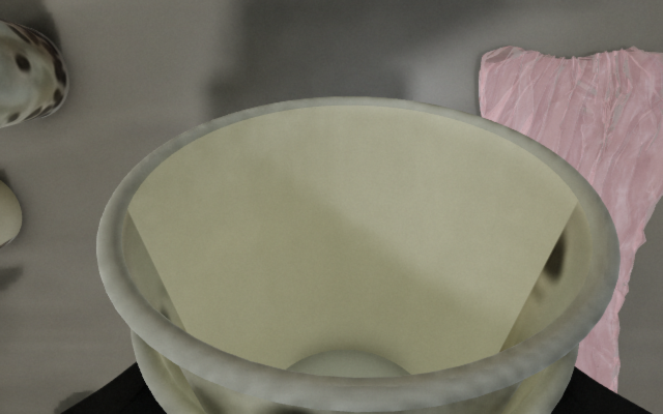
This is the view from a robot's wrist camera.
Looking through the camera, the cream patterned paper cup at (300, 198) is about 11.0 cm away.
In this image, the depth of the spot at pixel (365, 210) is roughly 11.4 cm.
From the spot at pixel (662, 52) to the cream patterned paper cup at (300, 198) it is 27.7 cm.
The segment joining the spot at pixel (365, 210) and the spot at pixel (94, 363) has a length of 30.9 cm.
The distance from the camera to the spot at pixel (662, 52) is 25.9 cm.
